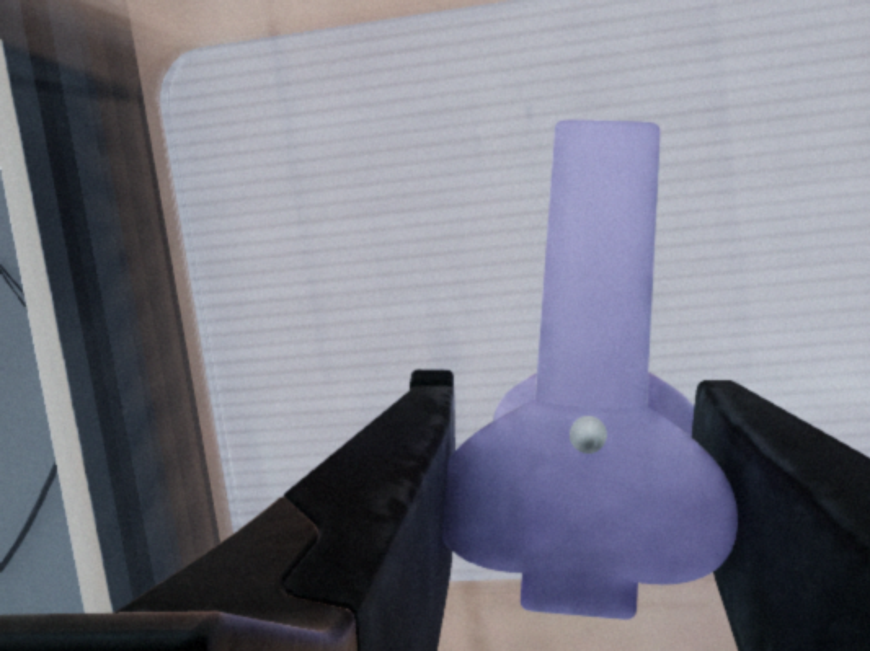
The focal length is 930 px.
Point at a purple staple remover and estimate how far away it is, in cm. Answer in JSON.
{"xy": [534, 493], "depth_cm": 9.5}
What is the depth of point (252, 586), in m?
0.06
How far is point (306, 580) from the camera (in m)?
0.06
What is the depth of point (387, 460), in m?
0.08
